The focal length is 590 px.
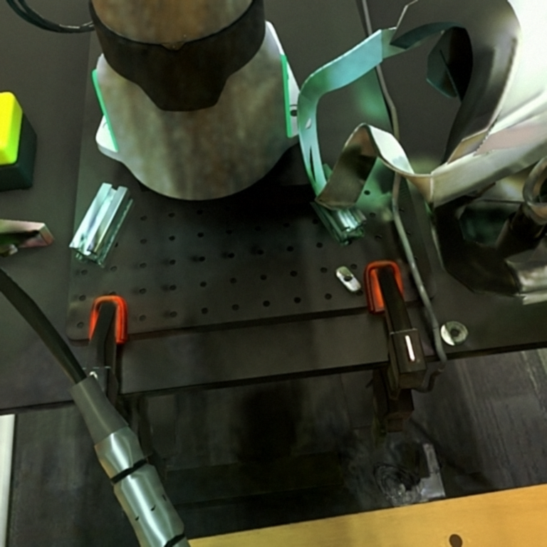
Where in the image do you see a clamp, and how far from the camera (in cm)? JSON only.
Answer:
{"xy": [379, 297], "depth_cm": 47.7}

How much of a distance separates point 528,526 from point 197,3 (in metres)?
0.390

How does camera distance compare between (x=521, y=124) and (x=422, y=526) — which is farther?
(x=422, y=526)

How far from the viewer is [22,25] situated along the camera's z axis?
713mm

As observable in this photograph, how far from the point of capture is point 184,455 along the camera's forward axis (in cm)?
127.4

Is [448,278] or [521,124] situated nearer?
[521,124]

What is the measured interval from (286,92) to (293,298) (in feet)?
0.541

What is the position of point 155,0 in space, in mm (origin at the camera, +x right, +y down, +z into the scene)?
(-69, -160, 345)

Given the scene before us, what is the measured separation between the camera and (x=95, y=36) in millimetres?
674

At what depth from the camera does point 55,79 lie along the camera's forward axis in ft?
2.164

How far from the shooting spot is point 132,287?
50.0 centimetres

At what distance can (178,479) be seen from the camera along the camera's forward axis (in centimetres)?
114.8

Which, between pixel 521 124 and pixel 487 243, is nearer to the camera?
pixel 521 124

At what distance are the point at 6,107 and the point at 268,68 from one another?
27.1 centimetres

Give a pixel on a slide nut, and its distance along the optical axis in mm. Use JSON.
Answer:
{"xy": [351, 288], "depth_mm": 481}

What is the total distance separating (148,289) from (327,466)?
77.6 cm

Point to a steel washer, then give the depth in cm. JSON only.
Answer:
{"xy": [461, 330], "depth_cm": 47.5}

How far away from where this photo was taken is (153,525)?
159 mm

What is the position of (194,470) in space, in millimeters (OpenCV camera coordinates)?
(-155, 385, 1155)

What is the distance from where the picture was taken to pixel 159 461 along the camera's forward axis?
59.9cm
